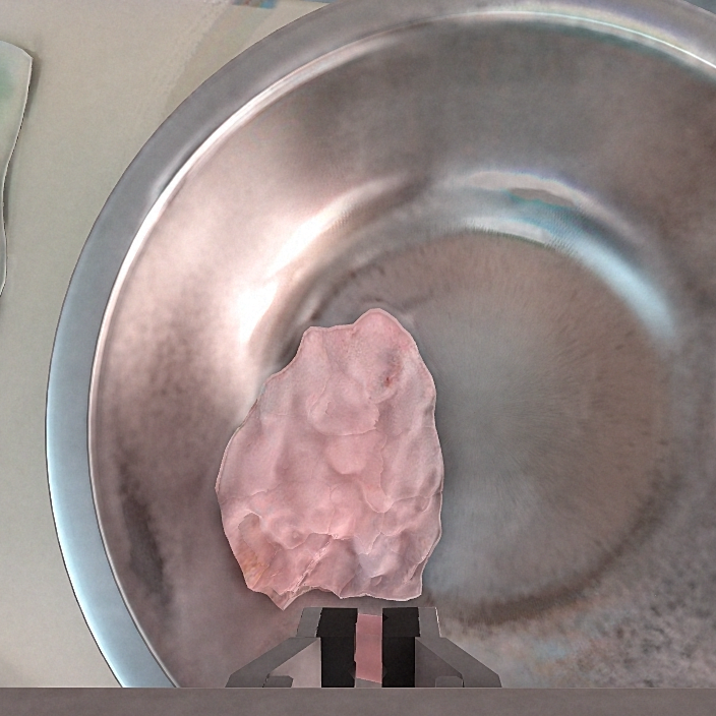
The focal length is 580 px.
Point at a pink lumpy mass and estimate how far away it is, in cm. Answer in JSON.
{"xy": [355, 404], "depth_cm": 23.8}
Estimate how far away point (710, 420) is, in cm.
24.3
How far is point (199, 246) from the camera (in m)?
0.21
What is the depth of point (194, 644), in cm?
19.6
